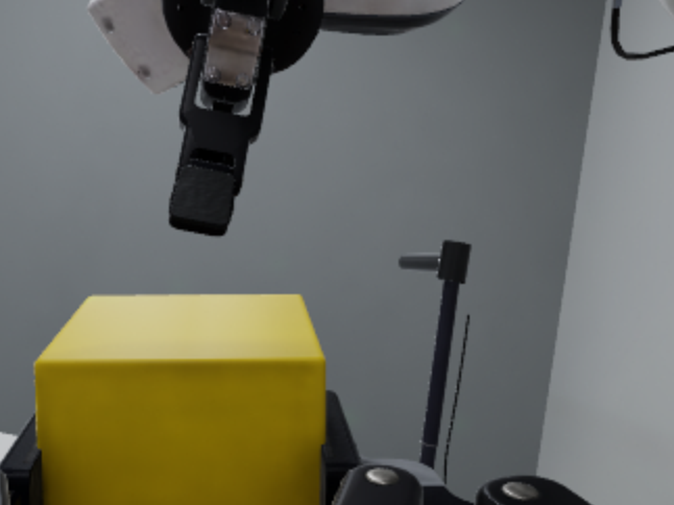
The spot at pixel (230, 163) is farther from the camera than the spot at pixel (174, 207) by 0.072 meters.
The spot at pixel (334, 23) lies at roughly 0.481 meters from the camera.
The distance between the camera and the spot at pixel (224, 99) comes out to 0.323 meters.
In the comparison between the spot at pixel (351, 17) and the spot at pixel (263, 76), the closer to the camera is the spot at pixel (263, 76).
In camera coordinates, the spot at pixel (293, 38) has a depth of 0.358 meters.
The actual distance between the spot at pixel (224, 99) and the spot at pixel (230, 163) is close to 0.040 meters.
